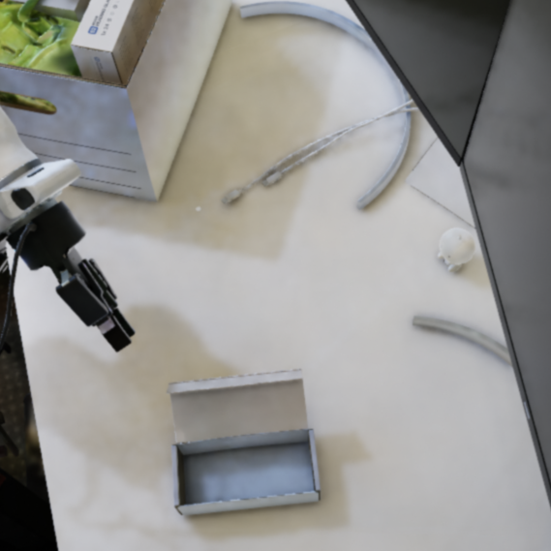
Q: Give the depth of the cable located at [275, 177] relative to the camera.
A: Depth: 127.6 centimeters.
Q: Calculate the distance from the cable located at [275, 177] to the monitor located at [432, 45].
A: About 35.4 centimeters, straight-line.
Q: Can you tell how far the small box located at [238, 416] is from the camera?
A: I'd estimate 106.3 centimeters.
Q: Can you tell how far the monitor located at [432, 45] is from the camera?
A: Roughly 99.3 centimeters.
Q: How much distance separates the camera from pixel [118, 214]?
A: About 127.2 centimeters from the camera.
Q: Let me know the depth of pixel [3, 410].
A: Approximately 212.5 centimeters.
